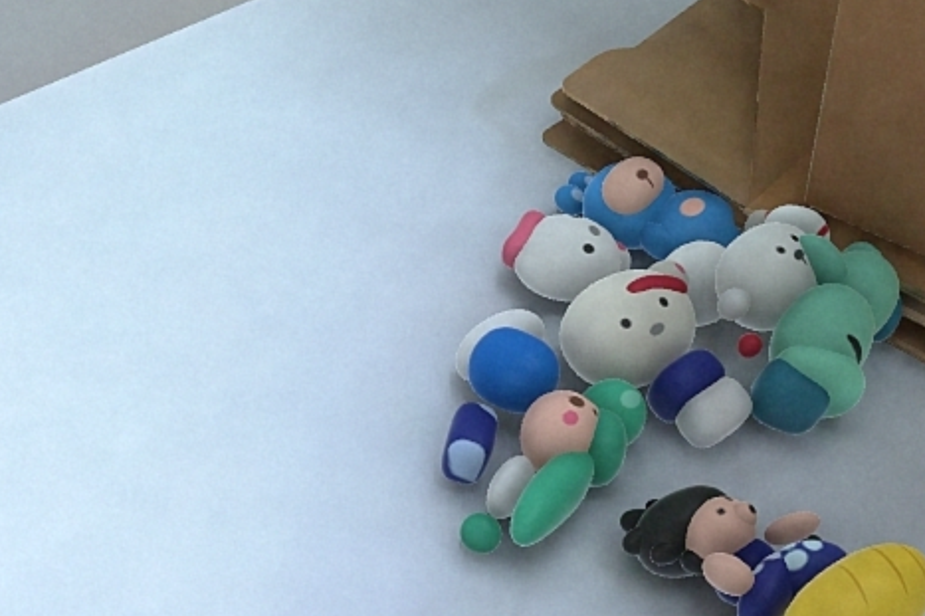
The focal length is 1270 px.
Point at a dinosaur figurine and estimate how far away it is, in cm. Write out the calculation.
Position in the image: (811, 353)
Edges: (778, 322), (869, 351)
Span in pixels = sqrt((869 - 778)**2 + (351 - 322)**2) = 96 px
Actual span ~ 2.7 cm
Depth = focal length * actual span / span in pixels = 1270 * 2.7 / 96 = 35.7 cm
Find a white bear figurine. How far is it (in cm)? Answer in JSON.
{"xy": [712, 278], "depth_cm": 39.2}
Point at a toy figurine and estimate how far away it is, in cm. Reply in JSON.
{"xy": [583, 454], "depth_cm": 34.1}
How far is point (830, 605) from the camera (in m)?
0.277
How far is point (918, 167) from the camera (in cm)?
37.3
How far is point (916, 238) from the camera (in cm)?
38.9
